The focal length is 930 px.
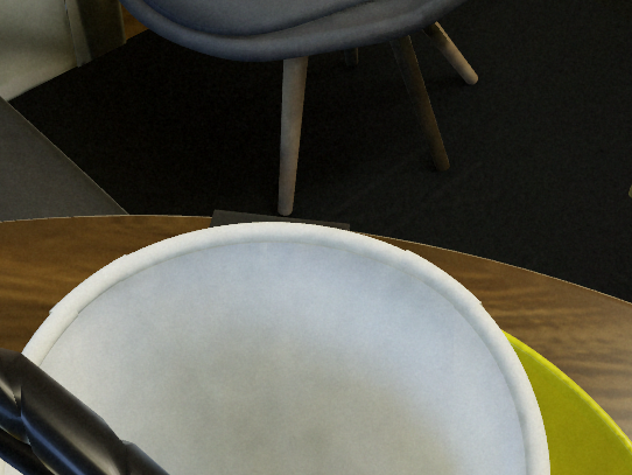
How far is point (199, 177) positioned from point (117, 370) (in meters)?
1.632

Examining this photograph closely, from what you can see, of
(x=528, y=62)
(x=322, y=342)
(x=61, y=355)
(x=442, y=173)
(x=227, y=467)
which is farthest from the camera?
(x=528, y=62)

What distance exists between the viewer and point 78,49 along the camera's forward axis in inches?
76.51

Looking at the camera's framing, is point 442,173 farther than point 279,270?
Yes

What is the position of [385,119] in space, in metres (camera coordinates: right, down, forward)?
(0.141, -0.239, 1.905)

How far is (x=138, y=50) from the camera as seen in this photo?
2.015 metres

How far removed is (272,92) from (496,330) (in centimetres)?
183.2

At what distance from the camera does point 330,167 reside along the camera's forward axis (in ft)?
5.939

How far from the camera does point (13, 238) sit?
32.7cm

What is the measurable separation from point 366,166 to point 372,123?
0.407 ft

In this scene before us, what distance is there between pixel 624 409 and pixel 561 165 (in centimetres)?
161.1

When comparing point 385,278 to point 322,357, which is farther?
point 322,357

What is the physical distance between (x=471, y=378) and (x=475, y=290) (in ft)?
0.545

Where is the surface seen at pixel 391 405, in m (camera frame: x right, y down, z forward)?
(0.015, 0.033, 0.180)

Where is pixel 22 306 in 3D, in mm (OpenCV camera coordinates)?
(-97, 23, 308)

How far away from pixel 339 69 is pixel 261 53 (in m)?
0.679

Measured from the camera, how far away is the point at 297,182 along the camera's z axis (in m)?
1.781

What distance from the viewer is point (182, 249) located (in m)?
0.153

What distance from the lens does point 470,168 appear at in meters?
1.823

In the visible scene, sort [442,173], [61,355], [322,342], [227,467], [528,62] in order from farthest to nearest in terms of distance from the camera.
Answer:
[528,62] → [442,173] → [227,467] → [322,342] → [61,355]

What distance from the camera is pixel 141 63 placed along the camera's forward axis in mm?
1988

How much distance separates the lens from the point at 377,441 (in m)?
0.191
